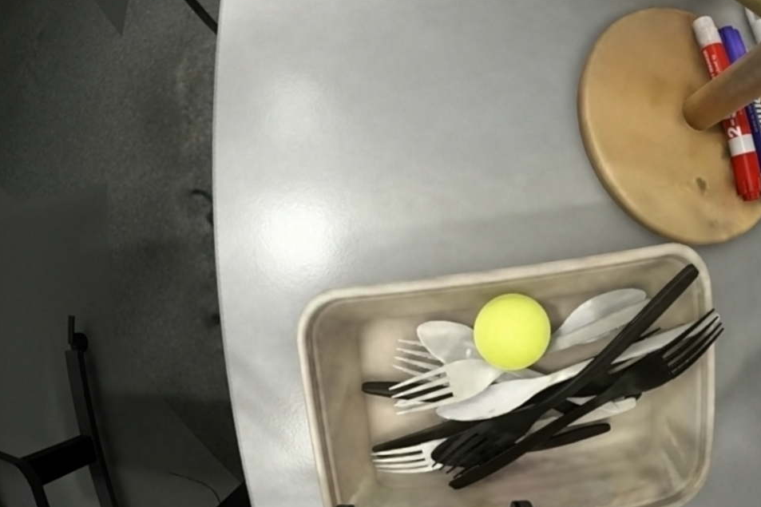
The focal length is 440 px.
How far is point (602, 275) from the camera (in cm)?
21.4
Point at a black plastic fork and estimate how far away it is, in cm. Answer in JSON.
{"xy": [506, 432], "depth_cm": 22.1}
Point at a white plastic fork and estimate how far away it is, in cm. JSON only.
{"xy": [430, 448], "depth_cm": 23.3}
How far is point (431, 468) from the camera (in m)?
0.237
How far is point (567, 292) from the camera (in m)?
0.237
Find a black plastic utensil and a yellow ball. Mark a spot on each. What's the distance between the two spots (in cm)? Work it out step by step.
Black plastic utensil: at (596, 428), depth ≈ 22.8 cm
Yellow ball: at (519, 324), depth ≈ 20.2 cm
Gap across the image ≈ 9.8 cm
Depth gap = 22.8 − 20.2 = 2.6 cm
Straight-line distance = √(gap across the image² + depth gap²) = √(9.8² + 2.6²) = 10.1 cm
